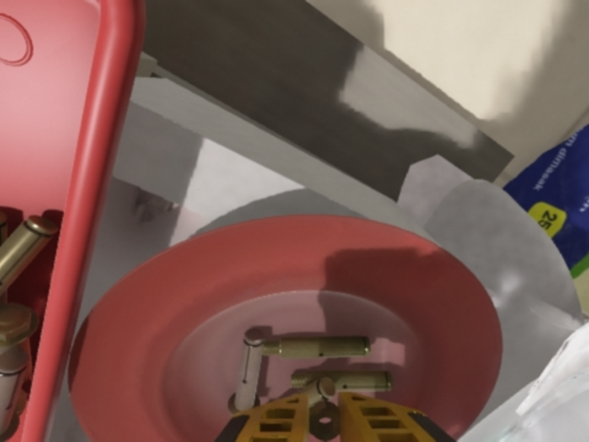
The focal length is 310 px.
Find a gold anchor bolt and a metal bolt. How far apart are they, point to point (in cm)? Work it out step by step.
Gold anchor bolt: pixel (339, 349), depth ≈ 16.9 cm
Metal bolt: pixel (248, 356), depth ≈ 16.3 cm
Difference across the image ≈ 4.9 cm
Depth difference = 16.9 − 16.3 = 0.6 cm
Straight-line distance = √(difference across the image² + depth difference²) = √(4.9² + 0.6²) = 4.9 cm
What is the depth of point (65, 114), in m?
0.116
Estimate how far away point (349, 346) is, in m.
0.170
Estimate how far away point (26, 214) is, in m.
0.131
